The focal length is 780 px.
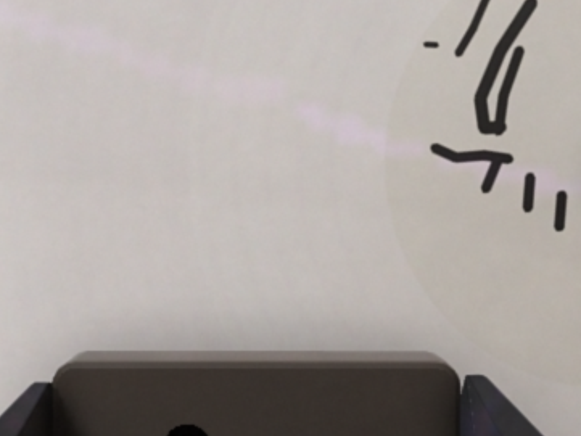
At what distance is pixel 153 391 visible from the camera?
0.129m

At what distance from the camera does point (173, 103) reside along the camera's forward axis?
167 millimetres

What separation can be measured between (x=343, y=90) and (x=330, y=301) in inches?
1.79

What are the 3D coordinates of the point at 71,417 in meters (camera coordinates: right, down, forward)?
(-0.037, 0.033, 0.129)

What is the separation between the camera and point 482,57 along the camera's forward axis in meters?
0.168

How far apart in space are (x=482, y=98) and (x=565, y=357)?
59 mm

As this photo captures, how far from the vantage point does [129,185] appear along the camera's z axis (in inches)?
6.57

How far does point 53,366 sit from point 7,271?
0.023m

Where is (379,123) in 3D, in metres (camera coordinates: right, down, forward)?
(0.019, -0.020, 0.168)

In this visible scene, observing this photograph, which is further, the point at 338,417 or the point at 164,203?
the point at 164,203

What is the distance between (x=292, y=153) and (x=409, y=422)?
6.4cm

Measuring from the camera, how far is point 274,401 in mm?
130

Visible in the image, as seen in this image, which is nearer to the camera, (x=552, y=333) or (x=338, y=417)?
(x=338, y=417)

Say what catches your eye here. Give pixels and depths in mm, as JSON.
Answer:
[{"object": "dark rectangular block", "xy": [169, 423], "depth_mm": 129}]

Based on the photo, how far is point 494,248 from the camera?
0.557 ft

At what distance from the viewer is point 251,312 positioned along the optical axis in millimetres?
169

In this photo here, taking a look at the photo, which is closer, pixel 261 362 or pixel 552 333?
pixel 261 362

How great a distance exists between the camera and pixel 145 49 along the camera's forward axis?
16.6 cm
